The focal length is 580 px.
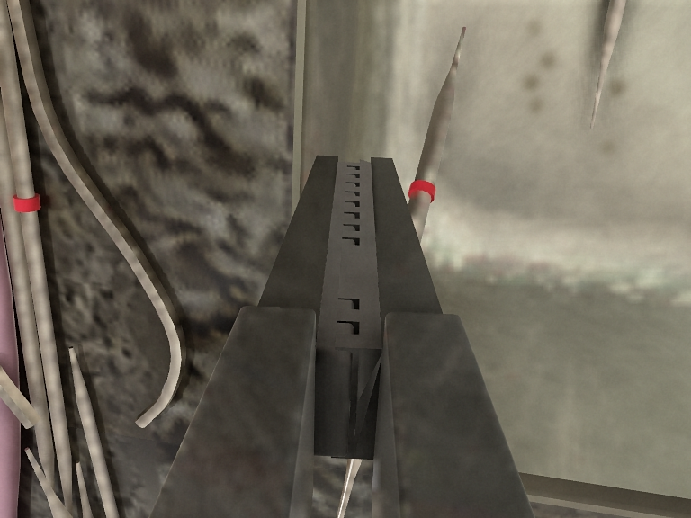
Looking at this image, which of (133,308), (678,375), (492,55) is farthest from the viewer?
(492,55)

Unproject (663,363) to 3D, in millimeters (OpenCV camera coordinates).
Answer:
(104, 34, 190)

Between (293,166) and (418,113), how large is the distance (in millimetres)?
119

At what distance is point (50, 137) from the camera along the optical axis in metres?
0.115

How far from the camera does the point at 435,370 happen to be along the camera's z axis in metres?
0.038

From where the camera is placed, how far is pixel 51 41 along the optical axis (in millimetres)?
112

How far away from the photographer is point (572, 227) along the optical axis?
0.229 metres

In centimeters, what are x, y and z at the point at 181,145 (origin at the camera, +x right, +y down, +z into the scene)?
(-3.3, -2.3, 11.6)

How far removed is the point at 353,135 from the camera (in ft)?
0.658

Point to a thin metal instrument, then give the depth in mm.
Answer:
[92, 192], 119 mm

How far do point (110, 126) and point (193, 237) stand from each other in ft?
0.091

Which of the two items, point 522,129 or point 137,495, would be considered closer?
point 137,495

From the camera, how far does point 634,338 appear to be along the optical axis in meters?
0.202

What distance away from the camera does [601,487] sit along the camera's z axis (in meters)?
0.141

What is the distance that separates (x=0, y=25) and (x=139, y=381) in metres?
0.082

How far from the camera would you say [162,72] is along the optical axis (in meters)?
0.111

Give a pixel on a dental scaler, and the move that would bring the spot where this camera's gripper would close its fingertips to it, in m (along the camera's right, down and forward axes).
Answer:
[437, 131], offset (0.025, -0.025, 0.068)

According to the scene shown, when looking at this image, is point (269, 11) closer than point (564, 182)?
Yes

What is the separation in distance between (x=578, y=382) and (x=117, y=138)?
14.6cm
